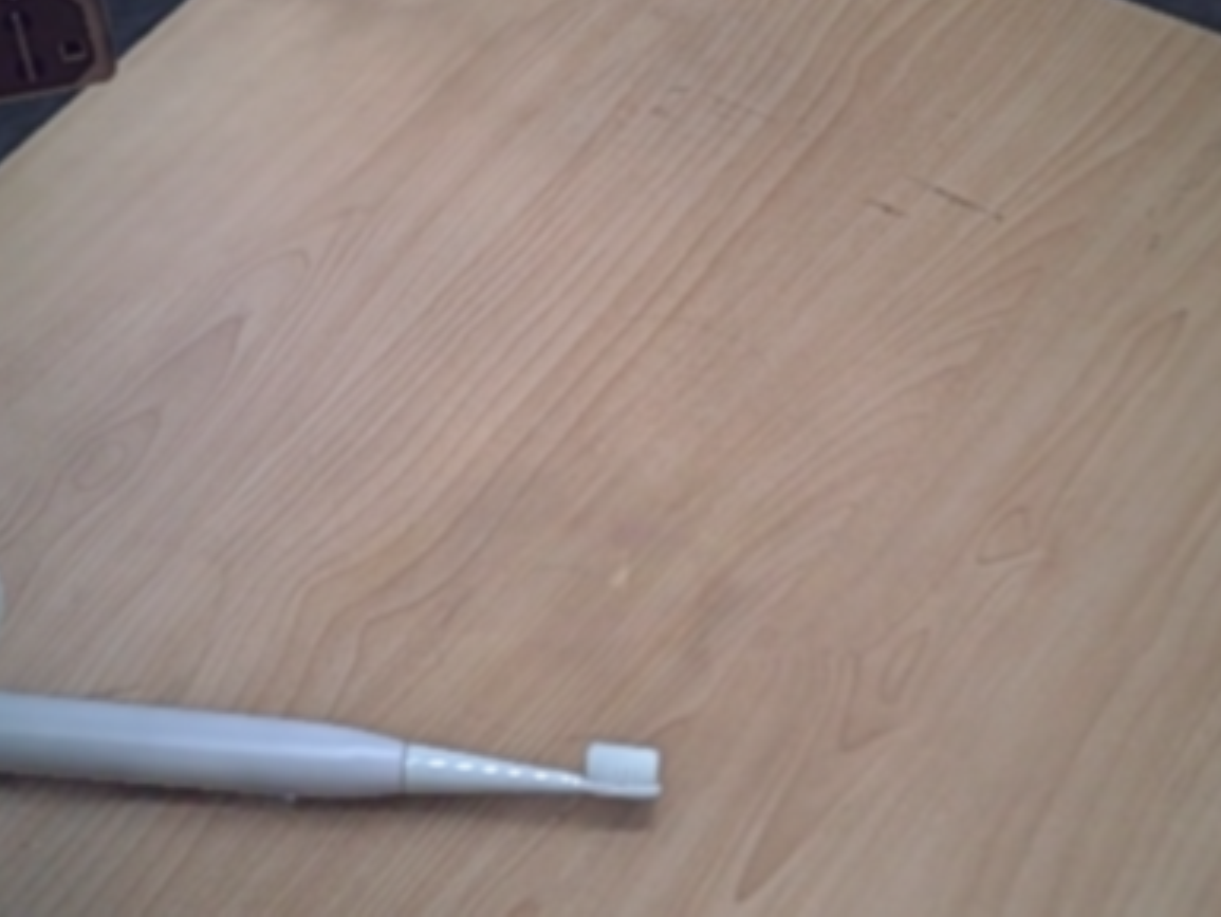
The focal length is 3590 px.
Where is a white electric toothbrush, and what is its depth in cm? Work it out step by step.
Position in the image: (195, 759)
Opposite edges: (310, 796), (316, 724)
Span in the image = sqrt((316 - 310)**2 + (796 - 724)**2) = 72 px
Physical span ~ 2.2 cm
Distance = focal length * physical span / span in the image = 3590 * 2.2 / 72 = 109.7 cm
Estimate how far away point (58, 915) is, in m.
1.088
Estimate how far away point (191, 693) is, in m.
1.155
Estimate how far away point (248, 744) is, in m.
1.110
